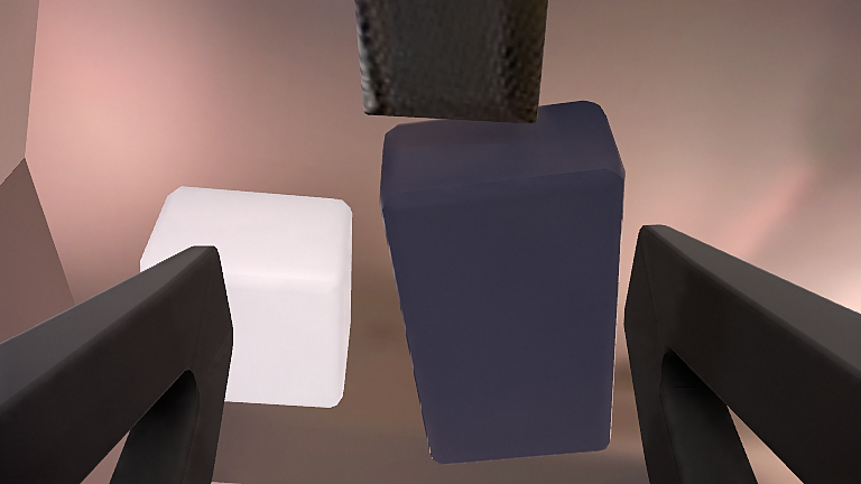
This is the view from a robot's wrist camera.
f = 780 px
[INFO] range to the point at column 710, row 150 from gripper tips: 0.103 meters
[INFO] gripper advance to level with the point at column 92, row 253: 0.081 meters
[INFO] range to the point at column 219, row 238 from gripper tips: 0.082 meters
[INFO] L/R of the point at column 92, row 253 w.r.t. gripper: Left
